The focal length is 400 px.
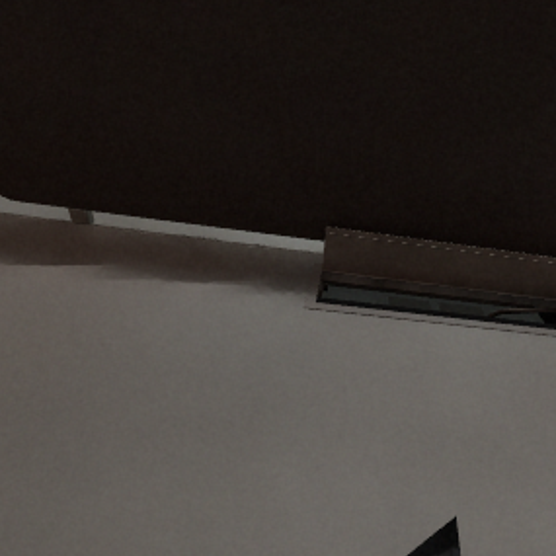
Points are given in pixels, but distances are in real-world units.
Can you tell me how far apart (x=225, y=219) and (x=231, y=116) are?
0.119 metres

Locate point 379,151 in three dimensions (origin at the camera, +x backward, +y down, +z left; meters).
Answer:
(-0.510, -0.138, -0.137)

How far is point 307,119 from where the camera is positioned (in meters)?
0.517

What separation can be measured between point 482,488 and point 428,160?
0.394 metres

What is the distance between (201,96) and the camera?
53.5 cm

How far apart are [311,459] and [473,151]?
414mm

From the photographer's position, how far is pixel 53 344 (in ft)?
1.277

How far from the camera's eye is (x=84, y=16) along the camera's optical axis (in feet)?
1.747

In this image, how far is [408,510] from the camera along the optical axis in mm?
215

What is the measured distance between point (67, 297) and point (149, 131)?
21.7 cm

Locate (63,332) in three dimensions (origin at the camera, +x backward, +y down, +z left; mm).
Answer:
(-405, 61, 167)

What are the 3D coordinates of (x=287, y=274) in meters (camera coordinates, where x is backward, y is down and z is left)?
(-0.523, 0.009, -0.028)

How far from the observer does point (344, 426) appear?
285 millimetres

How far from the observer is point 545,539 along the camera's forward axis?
0.610 ft

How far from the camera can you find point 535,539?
0.187 metres

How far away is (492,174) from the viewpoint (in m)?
0.486
